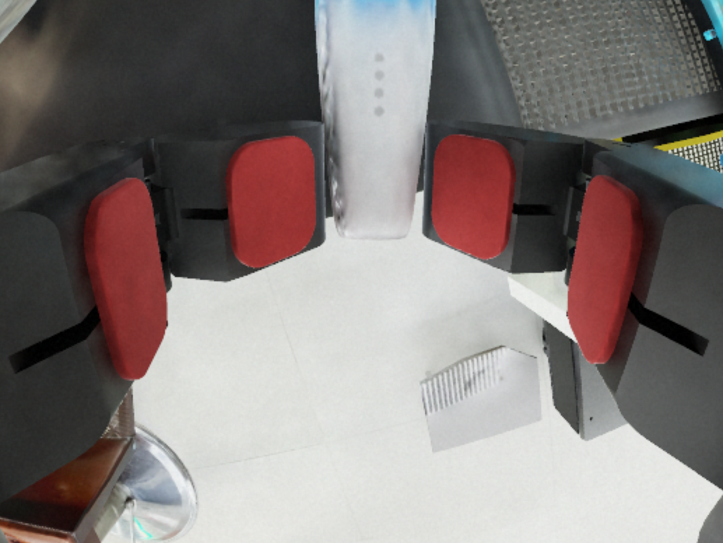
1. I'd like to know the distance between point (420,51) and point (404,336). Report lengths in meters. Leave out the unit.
1.168
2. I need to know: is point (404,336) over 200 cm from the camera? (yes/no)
no
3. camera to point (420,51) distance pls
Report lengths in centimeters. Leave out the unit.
12.9
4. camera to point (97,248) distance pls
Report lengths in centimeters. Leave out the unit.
5.9
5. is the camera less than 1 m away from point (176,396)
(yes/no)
no
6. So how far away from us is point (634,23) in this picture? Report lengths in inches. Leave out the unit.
6.5
